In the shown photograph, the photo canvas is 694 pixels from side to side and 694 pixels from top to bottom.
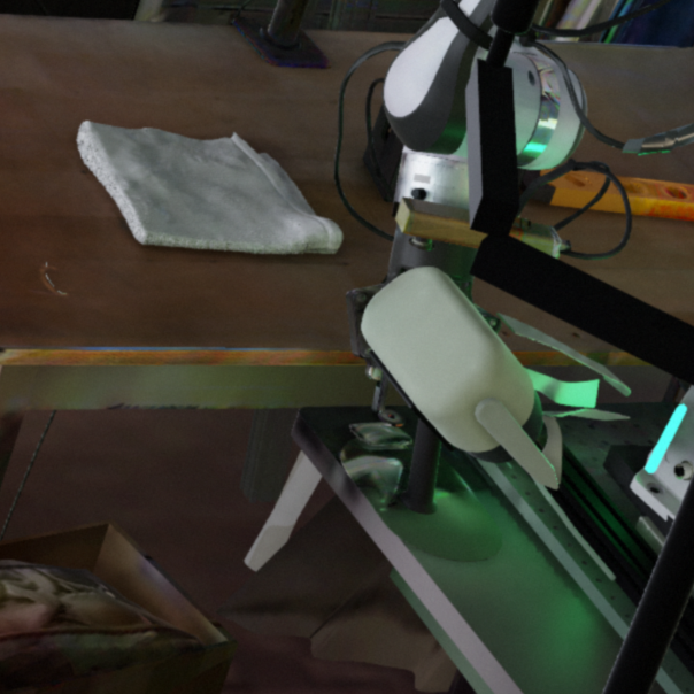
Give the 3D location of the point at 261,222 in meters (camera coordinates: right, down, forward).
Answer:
(-0.081, -0.117, 4.351)

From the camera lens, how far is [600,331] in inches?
138.45

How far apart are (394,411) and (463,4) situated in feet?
1.305

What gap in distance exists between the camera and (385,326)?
385.0cm

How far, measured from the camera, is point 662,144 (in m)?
3.838

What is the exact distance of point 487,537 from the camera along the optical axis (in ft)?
12.895

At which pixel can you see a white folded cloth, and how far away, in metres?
(224, 183), 4.399 metres

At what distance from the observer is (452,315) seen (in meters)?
3.818

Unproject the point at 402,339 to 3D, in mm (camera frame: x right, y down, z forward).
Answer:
(46, -6, 3830)

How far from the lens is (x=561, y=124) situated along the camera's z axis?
3939 mm

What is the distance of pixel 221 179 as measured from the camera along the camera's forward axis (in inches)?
173.27

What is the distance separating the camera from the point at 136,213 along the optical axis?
14.026 ft
